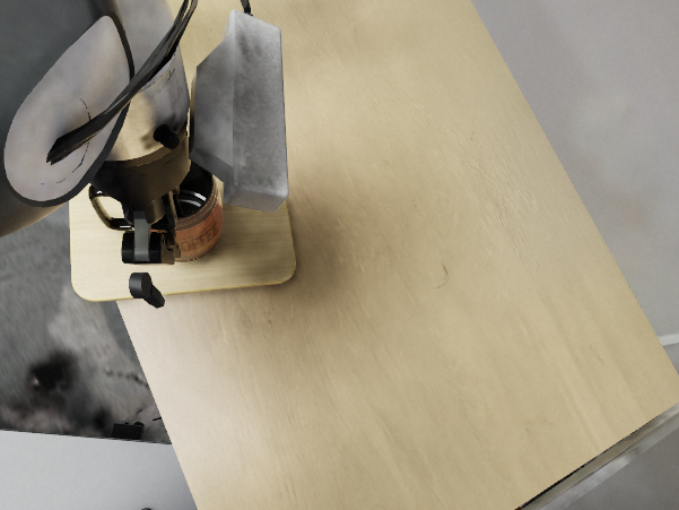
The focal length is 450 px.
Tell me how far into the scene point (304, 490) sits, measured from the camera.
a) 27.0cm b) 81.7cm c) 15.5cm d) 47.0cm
d) 47.0cm
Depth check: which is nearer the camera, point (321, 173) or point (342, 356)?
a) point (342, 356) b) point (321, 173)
a) point (342, 356)
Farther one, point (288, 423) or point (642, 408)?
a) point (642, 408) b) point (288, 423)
a) point (642, 408)
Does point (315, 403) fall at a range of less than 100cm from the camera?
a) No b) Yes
b) Yes
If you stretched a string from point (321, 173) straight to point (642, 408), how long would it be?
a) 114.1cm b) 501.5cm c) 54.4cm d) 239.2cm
c) 54.4cm
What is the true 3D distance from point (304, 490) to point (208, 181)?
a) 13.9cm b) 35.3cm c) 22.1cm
b) 35.3cm
